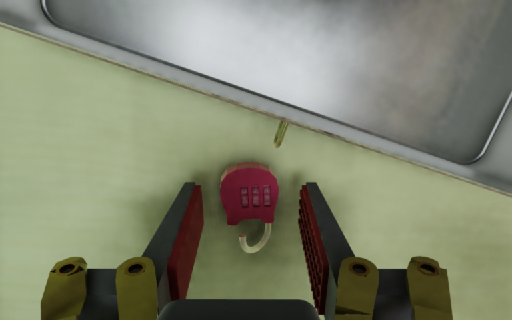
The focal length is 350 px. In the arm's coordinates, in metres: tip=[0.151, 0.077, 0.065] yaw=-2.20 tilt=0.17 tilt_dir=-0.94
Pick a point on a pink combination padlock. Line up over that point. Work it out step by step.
Pink combination padlock: pixel (257, 191)
Spot straight below the gripper: (249, 193)
Gap right in the image ≈ 0.004 m
Gap up in the image ≈ 0.002 m
Image right, in the arm's axes = (cos(yaw), sin(yaw)) = (cos(-2.20), sin(-2.20)) = (-0.589, -0.808)
Image up, in the arm's axes = (-sin(yaw), cos(yaw)) = (0.808, -0.589)
Move = gap right × image right + gap up × image up = 0.004 × (-0.589, -0.808) + 0.002 × (0.808, -0.589) = (-0.001, -0.004) m
Target = tip + move = (0.151, 0.077) + (-0.001, -0.004) = (0.150, 0.073) m
Length of the move = √((-0.001)² + (-0.004)²) = 0.004 m
Already lined up (within 0.02 m)? 0.004 < 0.02, so yes
